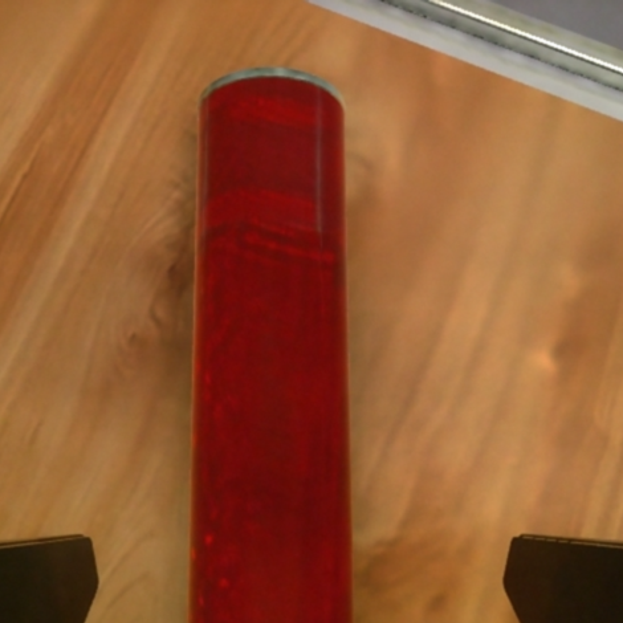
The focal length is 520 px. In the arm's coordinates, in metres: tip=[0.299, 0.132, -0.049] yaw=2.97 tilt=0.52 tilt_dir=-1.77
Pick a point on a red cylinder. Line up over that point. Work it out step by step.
Red cylinder: pixel (292, 562)
Where the gripper would land: (297, 532)
Gap right in the image ≈ -0.001 m
Gap up in the image ≈ -0.005 m
Image right, in the arm's axes = (cos(yaw), sin(yaw)) = (cos(2.97), sin(2.97)) = (-0.985, 0.171)
Image up, in the arm's axes = (-sin(yaw), cos(yaw)) = (-0.171, -0.985)
Move = gap right × image right + gap up × image up = -0.001 × (-0.985, 0.171) + (-0.005) × (-0.171, -0.985) = (0.002, 0.005) m
New position = tip + move = (0.299, 0.132) + (0.002, 0.005) = (0.301, 0.137) m
Length of the move = √(0.002² + 0.005²) = 0.005 m
Lined up to begin with (within 0.02 m)? 0.005 < 0.02, so yes
